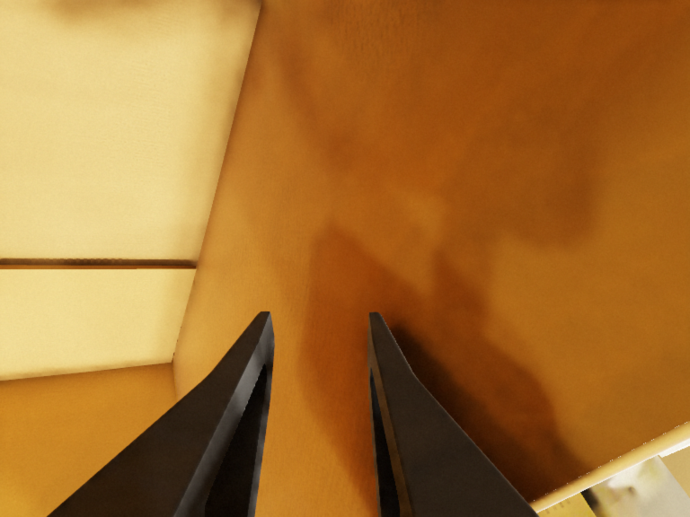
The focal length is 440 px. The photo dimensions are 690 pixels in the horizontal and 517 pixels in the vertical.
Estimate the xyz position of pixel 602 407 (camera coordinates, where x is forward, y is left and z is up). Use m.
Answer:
(0.076, -0.045, -0.026)

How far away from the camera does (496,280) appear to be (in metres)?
0.10

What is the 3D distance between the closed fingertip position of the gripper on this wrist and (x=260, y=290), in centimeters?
10.4

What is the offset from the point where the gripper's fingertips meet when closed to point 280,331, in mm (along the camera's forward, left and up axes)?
(72, 22, -14)

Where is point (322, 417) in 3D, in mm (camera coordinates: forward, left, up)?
(167, 9, -60)

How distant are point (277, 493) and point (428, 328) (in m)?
0.14

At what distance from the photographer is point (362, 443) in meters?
0.14

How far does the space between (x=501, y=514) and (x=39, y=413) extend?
0.44m

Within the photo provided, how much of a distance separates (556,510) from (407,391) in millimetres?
1323

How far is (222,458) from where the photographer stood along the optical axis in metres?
0.09

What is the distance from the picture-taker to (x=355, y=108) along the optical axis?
15.0 cm

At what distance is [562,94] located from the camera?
8.4 centimetres

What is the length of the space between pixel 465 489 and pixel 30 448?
0.42 m

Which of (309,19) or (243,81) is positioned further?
(243,81)

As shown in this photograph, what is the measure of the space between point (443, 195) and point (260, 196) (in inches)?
5.52

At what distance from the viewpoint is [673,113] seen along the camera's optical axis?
68 millimetres

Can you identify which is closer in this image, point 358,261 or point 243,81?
point 358,261

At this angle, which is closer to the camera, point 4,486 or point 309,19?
point 309,19

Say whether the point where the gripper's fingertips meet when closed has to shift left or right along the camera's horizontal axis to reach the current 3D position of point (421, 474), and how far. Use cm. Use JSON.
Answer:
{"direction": "right", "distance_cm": 2.0}

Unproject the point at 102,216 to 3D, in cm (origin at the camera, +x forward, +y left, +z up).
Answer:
(30.0, 16.5, 2.8)

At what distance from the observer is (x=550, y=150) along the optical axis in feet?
0.28

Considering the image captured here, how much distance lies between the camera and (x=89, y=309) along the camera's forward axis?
0.35 m

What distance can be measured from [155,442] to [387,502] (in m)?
0.06

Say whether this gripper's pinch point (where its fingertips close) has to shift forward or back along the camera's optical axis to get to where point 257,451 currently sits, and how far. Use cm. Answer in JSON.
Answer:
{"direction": "back", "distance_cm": 1.8}

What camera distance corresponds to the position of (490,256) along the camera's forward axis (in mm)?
98

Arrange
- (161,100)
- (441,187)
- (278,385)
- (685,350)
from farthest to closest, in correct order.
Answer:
(161,100) > (278,385) > (441,187) > (685,350)

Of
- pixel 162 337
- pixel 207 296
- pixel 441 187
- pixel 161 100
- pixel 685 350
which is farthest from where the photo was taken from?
pixel 162 337
